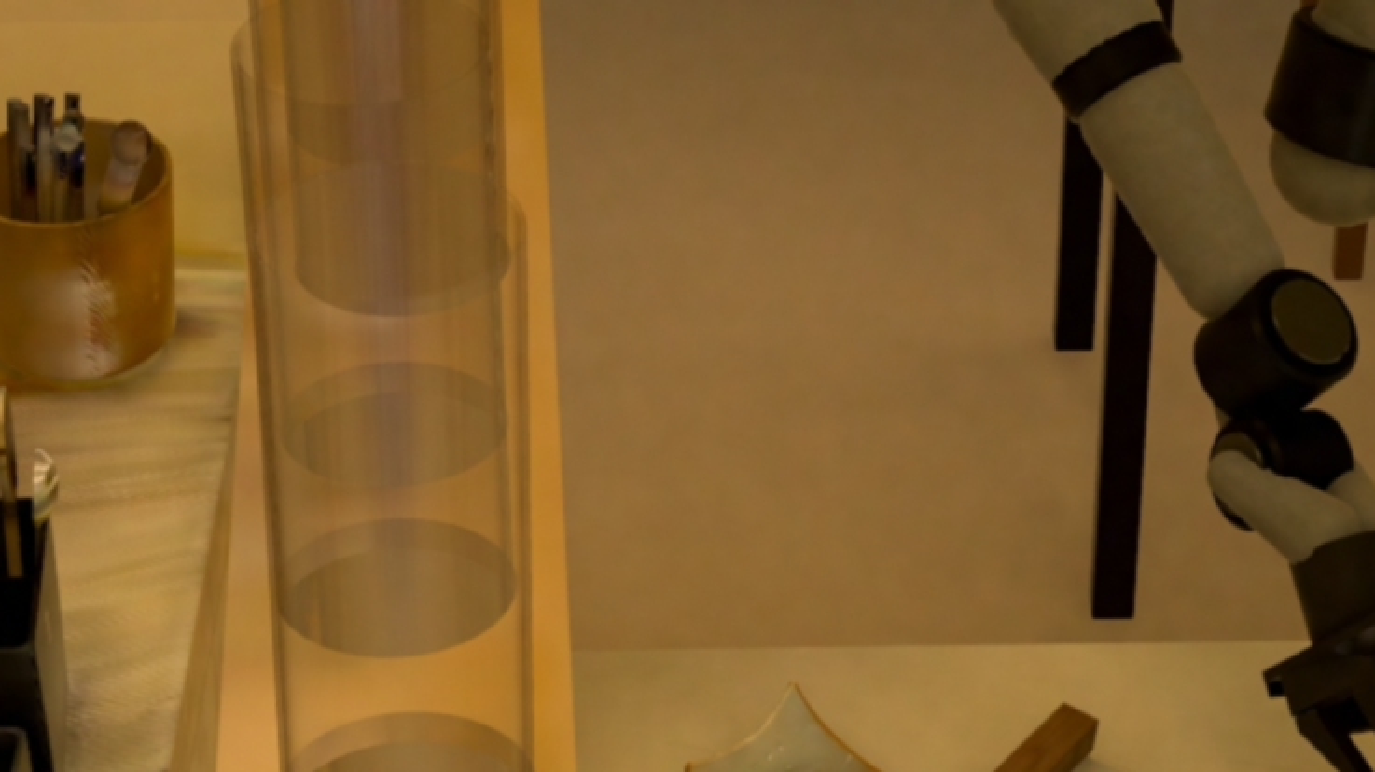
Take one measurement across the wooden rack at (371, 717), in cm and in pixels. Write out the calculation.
Real span: about 14.3 cm
Endpoints: (218, 723), (572, 710)
Apparent span = sqrt((572 - 218)^2 + (723 - 710)^2) = 354 px
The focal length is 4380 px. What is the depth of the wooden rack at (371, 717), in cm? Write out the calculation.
Distance from the camera = focal length * real span / apparent span = 4380 * 14.3 / 354 = 176.9 cm
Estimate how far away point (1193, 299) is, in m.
2.17
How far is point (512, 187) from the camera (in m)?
2.11
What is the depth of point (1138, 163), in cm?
217.0
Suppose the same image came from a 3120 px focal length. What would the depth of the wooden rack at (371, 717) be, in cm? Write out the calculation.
Distance from the camera = focal length * real span / apparent span = 3120 * 14.3 / 354 = 126.0 cm
